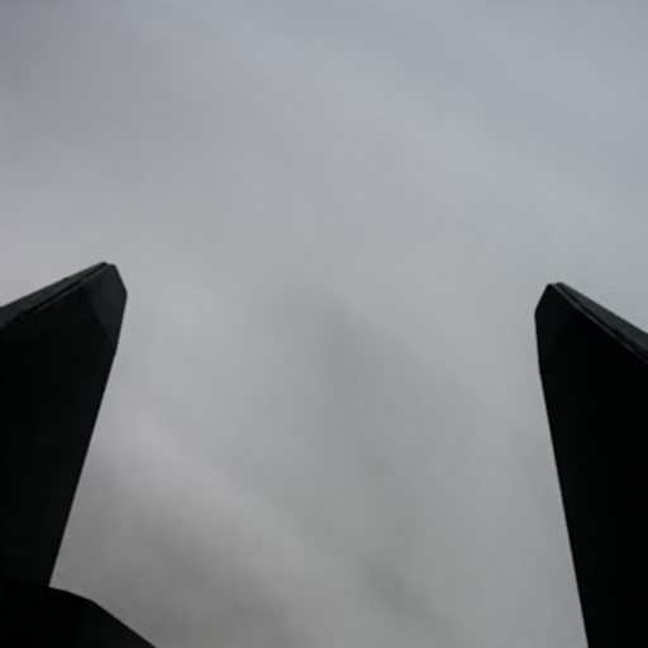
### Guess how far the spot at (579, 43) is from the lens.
27.6 centimetres

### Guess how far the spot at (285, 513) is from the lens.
19.1 centimetres

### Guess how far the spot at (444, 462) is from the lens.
19.7 centimetres

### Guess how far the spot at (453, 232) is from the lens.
23.4 centimetres

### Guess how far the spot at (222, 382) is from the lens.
21.0 centimetres

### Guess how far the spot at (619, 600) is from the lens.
10.9 centimetres

